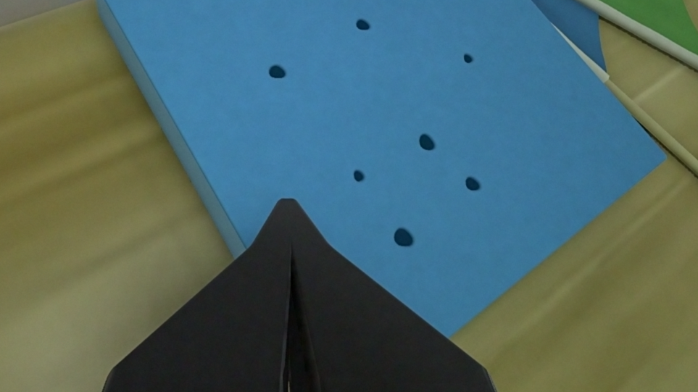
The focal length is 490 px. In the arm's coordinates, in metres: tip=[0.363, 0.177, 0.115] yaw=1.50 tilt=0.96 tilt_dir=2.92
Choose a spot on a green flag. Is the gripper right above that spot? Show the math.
Green flag: at (653, 17)
Spot straight below the gripper: (257, 252)
Error right in the picture: about 0.257 m
Error up in the picture: about 0.163 m
Picture right, in the arm's axes = (cos(yaw), sin(yaw)) = (cos(1.50), sin(1.50)) = (0.071, 0.997)
Picture up, in the arm's axes = (-sin(yaw), cos(yaw)) = (-0.997, 0.071)
Move = error right * picture right + error up * picture up = 0.257 * (0.071, 0.997) + 0.163 * (-0.997, 0.071) = (-0.144, 0.268) m
Goal = tip + move = (0.363, 0.177) + (-0.144, 0.268) = (0.219, 0.445) m
Distance to move = sqrt((-0.144)^2 + 0.268^2) = 0.304 m
Lined up (within 0.02 m)? 0.304 >= 0.02, so no
